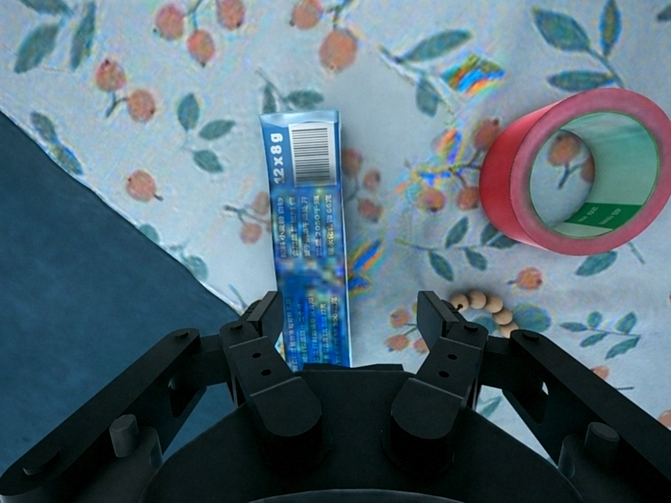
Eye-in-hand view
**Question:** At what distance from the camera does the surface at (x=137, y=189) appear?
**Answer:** 22.7 centimeters

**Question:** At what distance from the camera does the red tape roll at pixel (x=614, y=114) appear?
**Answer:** 16.5 centimeters

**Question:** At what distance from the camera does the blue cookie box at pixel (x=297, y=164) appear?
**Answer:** 16.9 centimeters

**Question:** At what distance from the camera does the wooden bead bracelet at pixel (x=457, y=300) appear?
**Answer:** 22.7 centimeters

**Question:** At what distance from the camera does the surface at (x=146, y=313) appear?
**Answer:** 25.4 centimeters

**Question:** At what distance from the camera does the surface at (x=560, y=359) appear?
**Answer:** 8.4 centimeters

